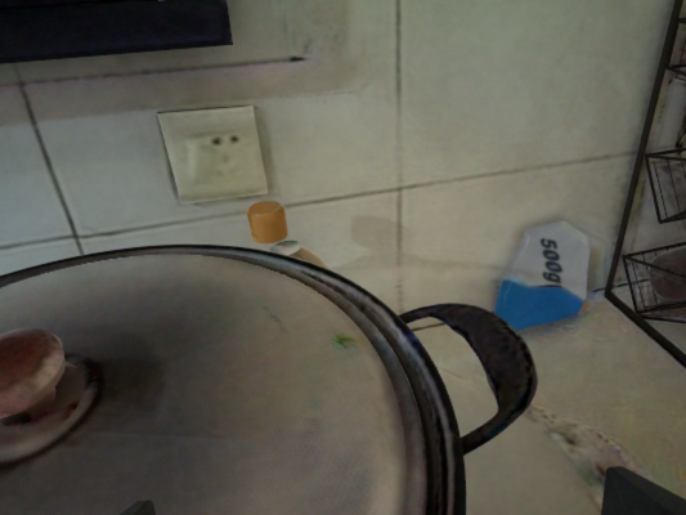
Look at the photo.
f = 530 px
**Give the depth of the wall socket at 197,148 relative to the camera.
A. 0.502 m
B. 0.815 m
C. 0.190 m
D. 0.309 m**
A

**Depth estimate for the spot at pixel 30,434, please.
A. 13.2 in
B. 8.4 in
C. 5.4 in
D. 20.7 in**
B

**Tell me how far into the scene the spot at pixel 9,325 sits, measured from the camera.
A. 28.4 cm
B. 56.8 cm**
A

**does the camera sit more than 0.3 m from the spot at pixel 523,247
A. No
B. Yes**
B

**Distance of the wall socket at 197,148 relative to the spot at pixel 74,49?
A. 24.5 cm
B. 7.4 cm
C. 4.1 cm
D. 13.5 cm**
D

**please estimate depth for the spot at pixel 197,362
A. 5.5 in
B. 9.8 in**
B

